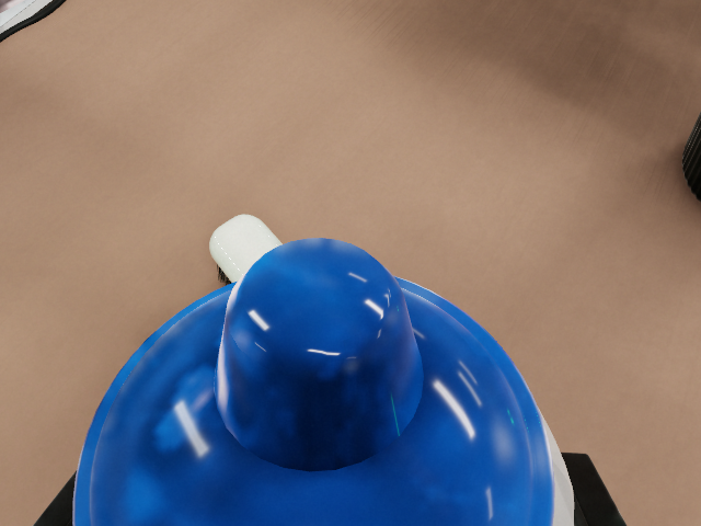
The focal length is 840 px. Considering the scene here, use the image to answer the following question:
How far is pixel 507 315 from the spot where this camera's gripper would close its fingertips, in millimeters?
391

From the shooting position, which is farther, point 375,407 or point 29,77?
point 29,77

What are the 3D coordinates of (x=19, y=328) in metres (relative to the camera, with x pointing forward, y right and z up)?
(0.547, -0.216, -0.043)

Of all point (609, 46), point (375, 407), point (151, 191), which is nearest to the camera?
point (375, 407)

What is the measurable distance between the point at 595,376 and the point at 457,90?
9.65 inches

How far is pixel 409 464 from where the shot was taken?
0.311ft

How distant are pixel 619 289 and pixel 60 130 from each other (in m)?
0.420

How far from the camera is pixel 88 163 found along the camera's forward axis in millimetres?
616

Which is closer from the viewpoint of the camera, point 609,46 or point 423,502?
point 423,502

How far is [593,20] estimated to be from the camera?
2.184 feet

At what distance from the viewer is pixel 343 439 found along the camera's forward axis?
0.092m

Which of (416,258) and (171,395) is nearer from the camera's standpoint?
(171,395)

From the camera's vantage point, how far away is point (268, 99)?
0.639 metres

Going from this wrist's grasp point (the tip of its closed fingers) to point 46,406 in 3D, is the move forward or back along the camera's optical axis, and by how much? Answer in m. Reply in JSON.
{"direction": "forward", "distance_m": 0.360}

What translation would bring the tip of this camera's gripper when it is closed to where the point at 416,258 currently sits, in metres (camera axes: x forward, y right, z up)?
(0.402, 0.046, 0.044)

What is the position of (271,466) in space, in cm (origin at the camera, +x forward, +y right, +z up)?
(9.4, -0.9, -2.3)

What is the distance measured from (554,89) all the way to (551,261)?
0.499ft

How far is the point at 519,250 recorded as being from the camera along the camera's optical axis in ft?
1.834

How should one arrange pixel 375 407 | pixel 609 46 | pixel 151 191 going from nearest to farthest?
pixel 375 407 < pixel 151 191 < pixel 609 46

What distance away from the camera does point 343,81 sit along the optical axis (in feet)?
2.116

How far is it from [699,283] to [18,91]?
20.48 inches

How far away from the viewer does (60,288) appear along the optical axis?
1.842ft

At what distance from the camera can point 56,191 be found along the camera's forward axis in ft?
1.981

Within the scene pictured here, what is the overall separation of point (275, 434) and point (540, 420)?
0.122ft

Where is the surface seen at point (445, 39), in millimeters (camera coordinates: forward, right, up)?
(662, 75, 176)

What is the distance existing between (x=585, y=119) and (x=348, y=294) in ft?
1.843

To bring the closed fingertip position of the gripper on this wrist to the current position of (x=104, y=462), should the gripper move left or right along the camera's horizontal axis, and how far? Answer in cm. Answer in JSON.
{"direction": "left", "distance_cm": 2.8}
